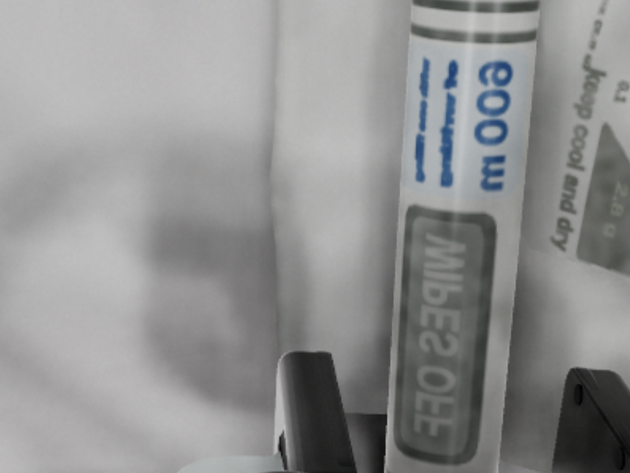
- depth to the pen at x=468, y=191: 0.16 metres.
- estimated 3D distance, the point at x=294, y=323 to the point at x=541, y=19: 0.05 metres.
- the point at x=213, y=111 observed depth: 0.17 metres.
